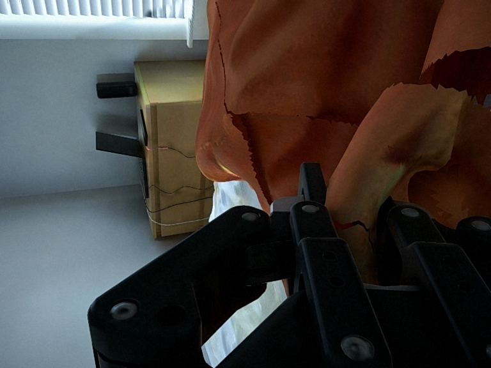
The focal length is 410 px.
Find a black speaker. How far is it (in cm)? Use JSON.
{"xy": [104, 88], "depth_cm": 197.8}
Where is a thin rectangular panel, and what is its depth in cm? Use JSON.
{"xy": [113, 149], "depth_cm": 201.3}
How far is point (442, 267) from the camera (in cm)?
9.3
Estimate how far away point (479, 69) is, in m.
0.211
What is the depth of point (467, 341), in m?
0.074
